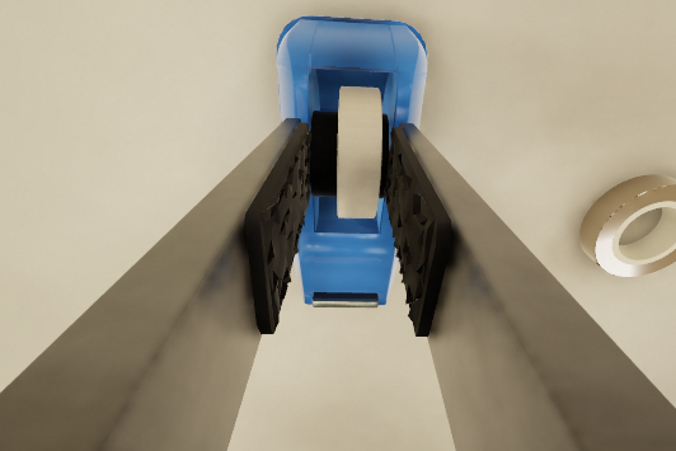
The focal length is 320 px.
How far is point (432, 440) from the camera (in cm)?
25.4
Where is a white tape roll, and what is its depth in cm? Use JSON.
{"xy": [352, 161], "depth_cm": 8.3}
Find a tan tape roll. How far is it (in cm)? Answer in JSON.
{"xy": [600, 231], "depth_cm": 14.9}
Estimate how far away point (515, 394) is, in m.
0.025
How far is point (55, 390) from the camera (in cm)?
1.9
